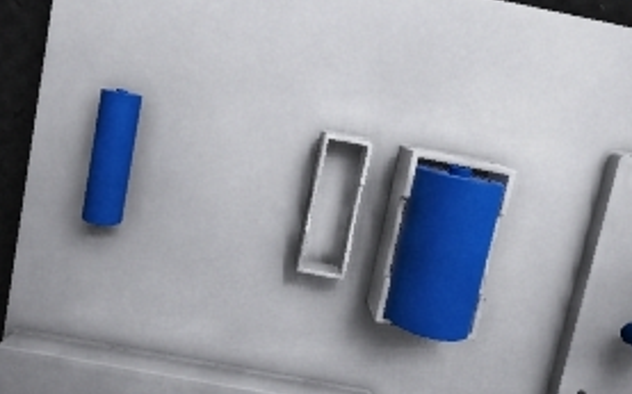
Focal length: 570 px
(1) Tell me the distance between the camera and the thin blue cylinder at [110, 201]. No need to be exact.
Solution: Approximately 0.21 m.
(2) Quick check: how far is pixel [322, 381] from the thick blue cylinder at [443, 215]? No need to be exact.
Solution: Approximately 0.09 m.
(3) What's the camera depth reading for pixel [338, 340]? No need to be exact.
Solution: Approximately 0.24 m.
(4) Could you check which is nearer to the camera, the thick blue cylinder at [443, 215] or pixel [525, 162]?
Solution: The thick blue cylinder at [443, 215].
